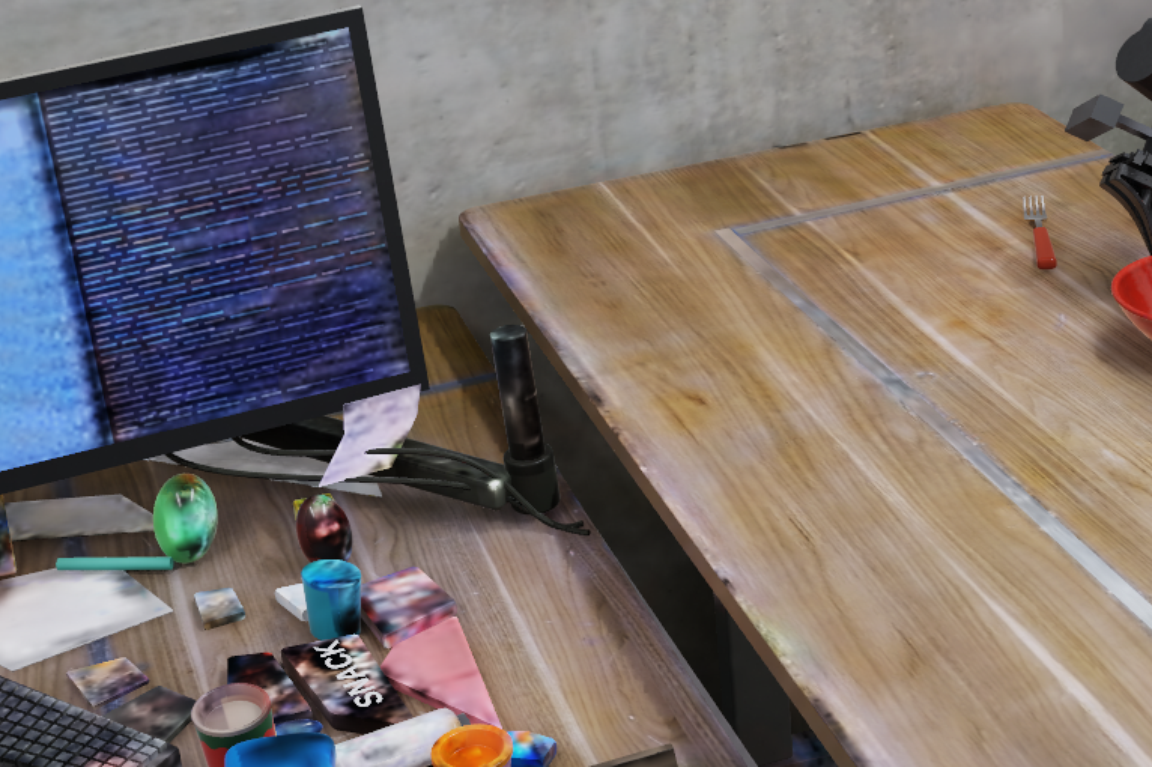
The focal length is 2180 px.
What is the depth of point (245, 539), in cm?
211.6
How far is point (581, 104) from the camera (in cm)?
257.6
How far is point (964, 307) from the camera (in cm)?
218.8
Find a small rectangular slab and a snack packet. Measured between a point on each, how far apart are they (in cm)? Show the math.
Small rectangular slab: pixel (87, 679), depth ~ 190.2 cm
Snack packet: pixel (334, 666), depth ~ 186.4 cm
Gap in the image plane ~ 22.1 cm
Depth gap = 190.2 - 186.4 = 3.8 cm
Total distance = sqrt(gap in the image plane**2 + depth gap**2) = sqrt(22.1**2 + 3.8**2) = 22.4 cm
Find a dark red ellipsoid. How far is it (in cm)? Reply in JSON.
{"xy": [327, 534], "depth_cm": 201.9}
